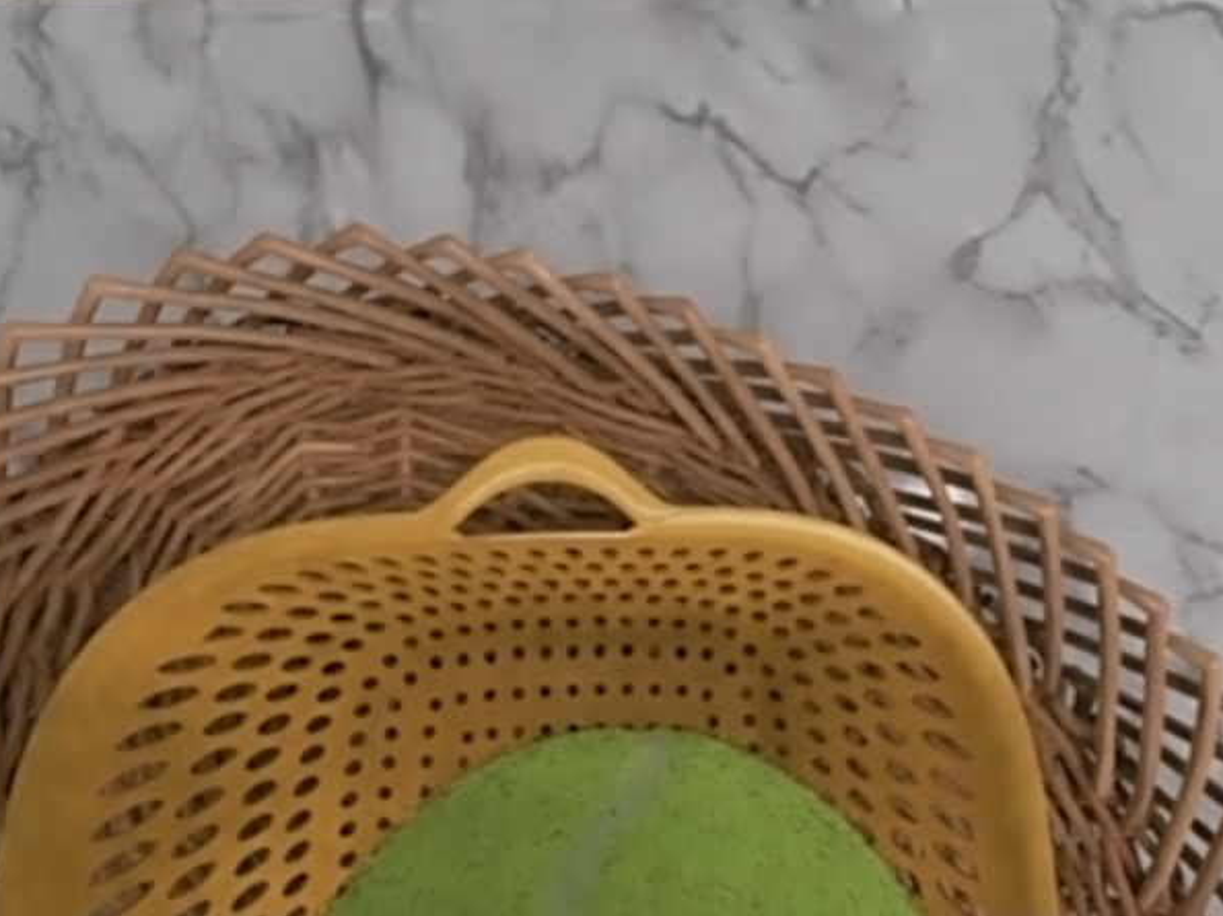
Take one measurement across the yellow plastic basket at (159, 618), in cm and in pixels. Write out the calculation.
Real span ≈ 15.3 cm
Opposite edges: (14, 782), (997, 652)
Span in the image = √((997 - 14)² + (782 - 652)²) = 992 px
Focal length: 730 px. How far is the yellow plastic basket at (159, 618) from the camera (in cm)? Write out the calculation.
Depth = focal length · real span / span in the image = 730 · 15.3 / 992 = 11.3 cm
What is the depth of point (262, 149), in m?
0.212
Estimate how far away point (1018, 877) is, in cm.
11.7
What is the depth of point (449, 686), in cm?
17.8
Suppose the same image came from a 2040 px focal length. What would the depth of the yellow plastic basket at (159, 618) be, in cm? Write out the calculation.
Depth = focal length · real span / span in the image = 2040 · 15.3 / 992 = 31.5 cm
